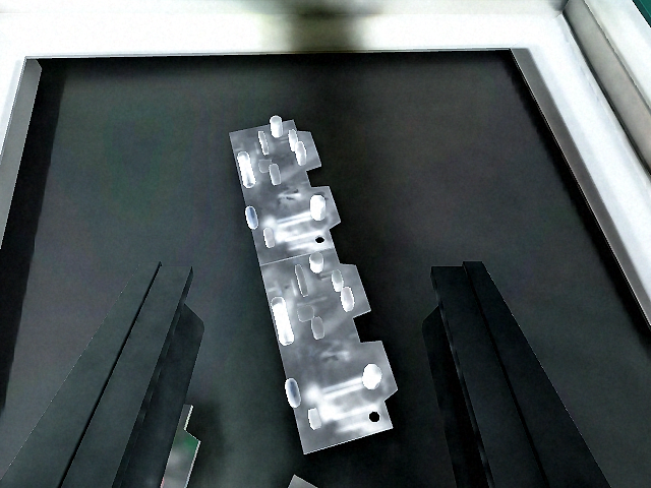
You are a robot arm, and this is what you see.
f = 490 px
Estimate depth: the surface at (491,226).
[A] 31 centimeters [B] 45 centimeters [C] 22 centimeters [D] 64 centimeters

[C]

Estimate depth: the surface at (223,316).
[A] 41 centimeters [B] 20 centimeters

[B]

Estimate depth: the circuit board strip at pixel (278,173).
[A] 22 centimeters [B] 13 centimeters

[A]

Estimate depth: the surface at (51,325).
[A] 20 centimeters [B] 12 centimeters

[A]

